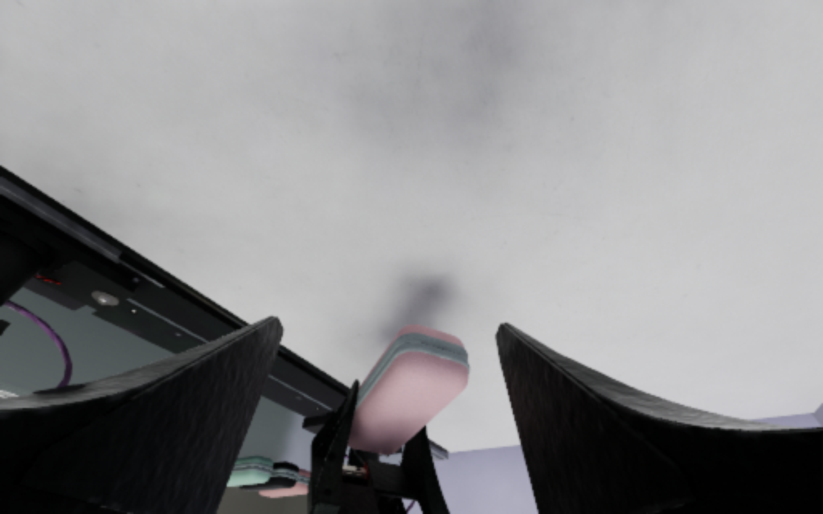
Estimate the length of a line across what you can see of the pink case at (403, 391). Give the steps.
Physical size ≈ 7.3 cm
Opposite edges: (371, 369), (436, 415)
Apparent size = √((436 - 371)² + (415 - 369)²) = 80 px
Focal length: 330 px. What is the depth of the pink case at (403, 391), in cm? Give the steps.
Depth = focal length · physical size / apparent size = 330 · 7.3 / 80 = 30.1 cm
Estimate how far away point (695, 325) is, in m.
0.409
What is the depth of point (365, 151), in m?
0.252
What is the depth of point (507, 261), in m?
0.335
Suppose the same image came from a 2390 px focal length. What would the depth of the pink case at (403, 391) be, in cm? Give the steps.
Depth = focal length · physical size / apparent size = 2390 · 7.3 / 80 = 218.1 cm
